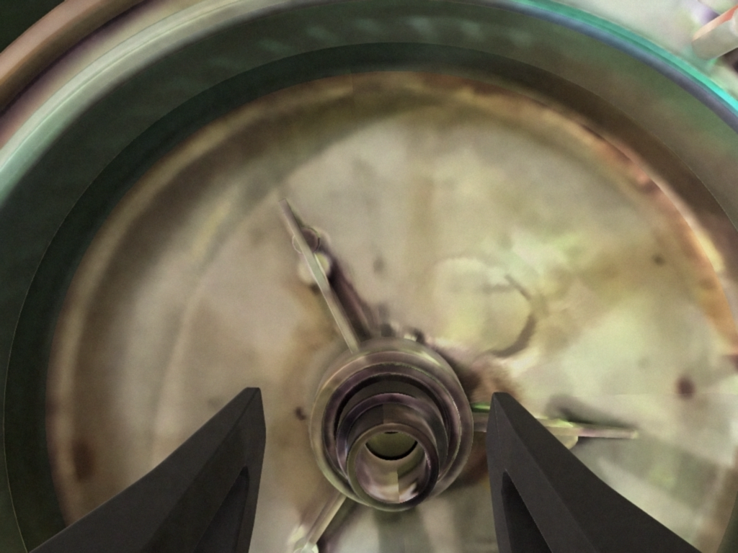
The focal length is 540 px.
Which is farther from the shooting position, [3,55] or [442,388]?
[442,388]

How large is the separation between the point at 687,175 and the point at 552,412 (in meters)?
0.064

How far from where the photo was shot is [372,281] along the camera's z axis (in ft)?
0.445

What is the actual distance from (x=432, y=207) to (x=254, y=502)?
7.6cm

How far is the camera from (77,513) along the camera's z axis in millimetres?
131

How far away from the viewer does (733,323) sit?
0.122 metres

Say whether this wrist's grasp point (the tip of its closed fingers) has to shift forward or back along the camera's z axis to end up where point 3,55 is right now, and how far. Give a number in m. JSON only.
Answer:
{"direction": "back", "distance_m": 0.022}

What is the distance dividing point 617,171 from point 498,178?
0.026m

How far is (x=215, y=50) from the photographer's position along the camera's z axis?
0.315ft

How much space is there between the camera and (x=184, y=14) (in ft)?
0.292

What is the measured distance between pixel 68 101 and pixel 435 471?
0.309 ft

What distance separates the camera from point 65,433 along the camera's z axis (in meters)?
0.130

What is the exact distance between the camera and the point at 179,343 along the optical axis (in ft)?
0.441

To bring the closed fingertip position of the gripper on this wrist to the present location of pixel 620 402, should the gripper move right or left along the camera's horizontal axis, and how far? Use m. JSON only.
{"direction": "right", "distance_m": 0.061}

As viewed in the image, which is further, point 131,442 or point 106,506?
point 131,442

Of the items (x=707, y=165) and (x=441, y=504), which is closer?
(x=707, y=165)

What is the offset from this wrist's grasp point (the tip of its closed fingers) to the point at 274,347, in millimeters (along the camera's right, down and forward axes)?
(-25, -10, 28)

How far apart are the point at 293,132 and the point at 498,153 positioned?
4.8cm

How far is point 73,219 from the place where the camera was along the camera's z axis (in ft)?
0.381

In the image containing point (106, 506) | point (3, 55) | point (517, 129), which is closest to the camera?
point (106, 506)

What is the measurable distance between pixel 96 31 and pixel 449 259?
87 millimetres

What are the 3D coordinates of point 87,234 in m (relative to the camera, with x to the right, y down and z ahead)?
(-0.064, -0.010, 0.122)

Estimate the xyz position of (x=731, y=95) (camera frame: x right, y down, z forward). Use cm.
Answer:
(5.8, -2.9, 8.6)

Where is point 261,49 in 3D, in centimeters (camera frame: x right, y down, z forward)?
(-2.0, -4.3, 10.2)

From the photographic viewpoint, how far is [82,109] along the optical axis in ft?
0.299

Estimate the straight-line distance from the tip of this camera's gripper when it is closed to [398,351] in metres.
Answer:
0.019

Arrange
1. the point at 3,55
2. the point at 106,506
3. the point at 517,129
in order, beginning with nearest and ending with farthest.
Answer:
the point at 106,506, the point at 3,55, the point at 517,129
